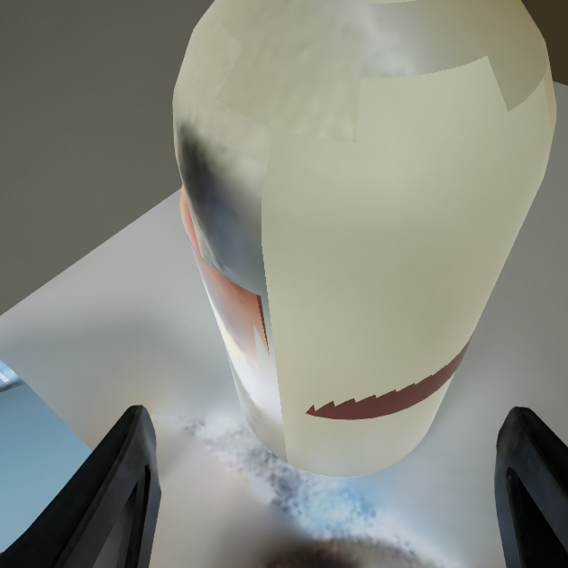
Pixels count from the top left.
(1) The spot at <358, 374> to the spot at <296, 237>, how far in cm? Round it. Answer in JSON.
Solution: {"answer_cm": 4}
(2) The spot at <341, 230> to the spot at <537, 456>, how far in cm? Round it. Answer in JSON.
Solution: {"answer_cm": 6}
(3) The spot at <323, 110> to the spot at <514, 4>, how far in cm? Round it. Answer in JSON.
Solution: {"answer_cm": 4}
(4) I want to know how far the spot at <514, 4> is from the camera. [cm] Round it. Answer in JSON.
Solution: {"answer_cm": 7}
(5) How far from the camera would you say the spot at <323, 110> is in cm? Round it. Answer in JSON.
Solution: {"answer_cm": 7}
(6) Depth-wise, which is further back, the spot at <371, 24> or the spot at <358, 374>? Answer in JSON.
Solution: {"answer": "spot at <358, 374>"}
